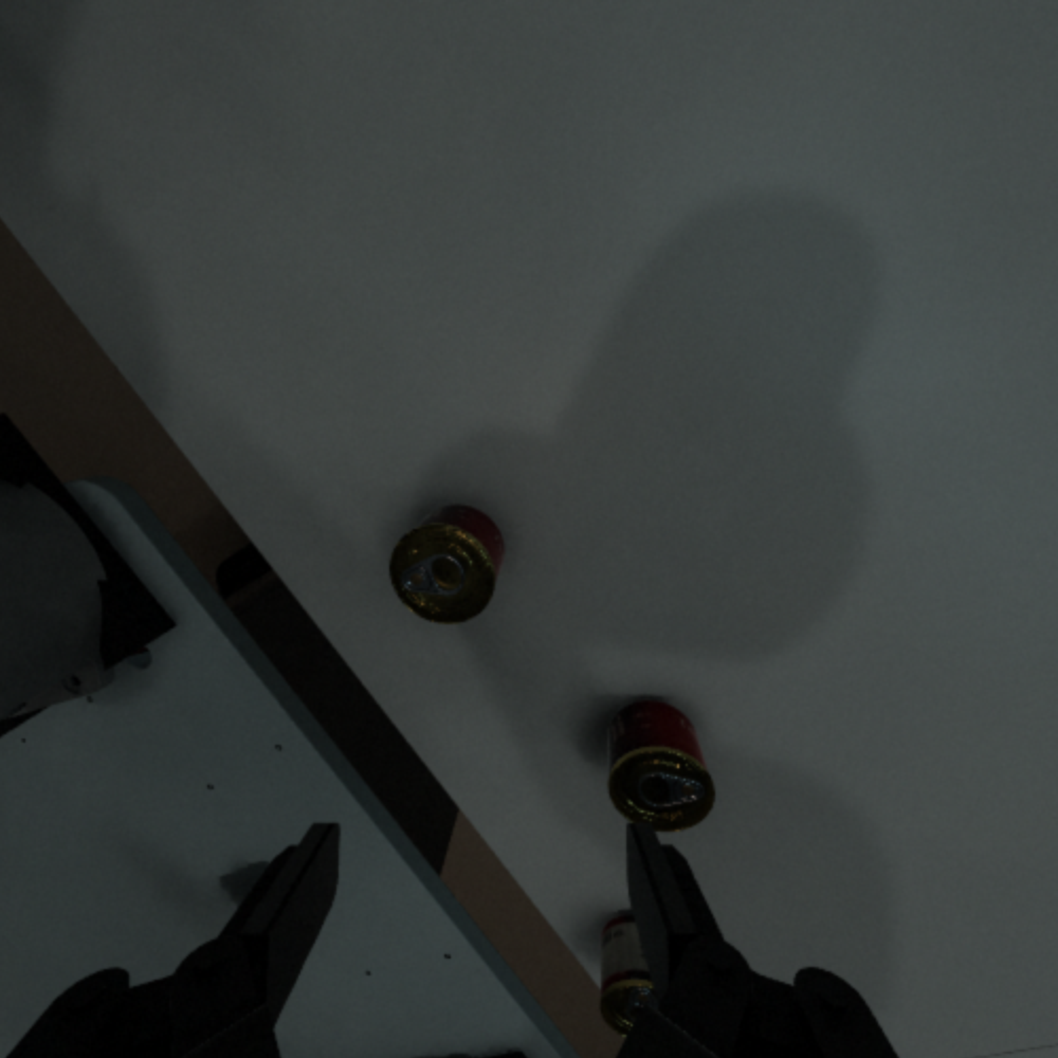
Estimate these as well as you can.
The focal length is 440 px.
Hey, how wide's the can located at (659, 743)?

About 47 mm

